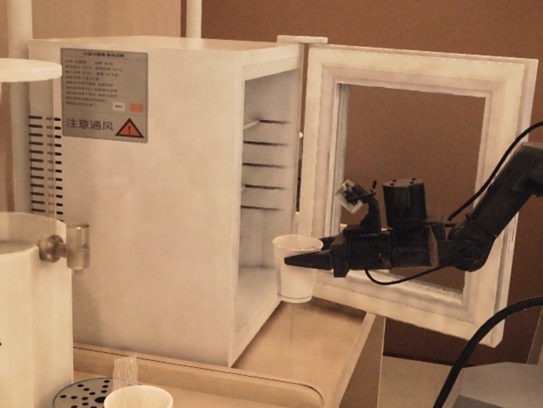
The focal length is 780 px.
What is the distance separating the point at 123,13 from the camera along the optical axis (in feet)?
6.117

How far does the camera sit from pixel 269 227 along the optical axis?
1.400 m

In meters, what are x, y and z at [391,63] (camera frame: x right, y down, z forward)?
(0.190, -0.222, 1.229)

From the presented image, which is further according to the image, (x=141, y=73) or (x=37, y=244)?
(x=141, y=73)

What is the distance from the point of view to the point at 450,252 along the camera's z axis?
41.57 inches

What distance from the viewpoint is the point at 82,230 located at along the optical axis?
872mm

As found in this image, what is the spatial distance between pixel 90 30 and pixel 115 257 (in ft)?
2.579

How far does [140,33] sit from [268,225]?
0.804 metres

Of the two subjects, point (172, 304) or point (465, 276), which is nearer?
point (172, 304)

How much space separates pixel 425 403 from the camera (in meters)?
2.925

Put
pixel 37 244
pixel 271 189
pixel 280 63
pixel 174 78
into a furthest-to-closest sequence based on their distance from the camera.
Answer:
pixel 271 189 → pixel 280 63 → pixel 174 78 → pixel 37 244

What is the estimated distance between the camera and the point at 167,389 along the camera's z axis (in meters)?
1.065

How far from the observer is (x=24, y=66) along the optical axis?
2.856 feet

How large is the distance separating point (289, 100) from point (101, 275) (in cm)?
45.2

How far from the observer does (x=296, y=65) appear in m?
1.305

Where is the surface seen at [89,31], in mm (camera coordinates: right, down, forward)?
(-403, -380, 1711)

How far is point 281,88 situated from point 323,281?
347 mm
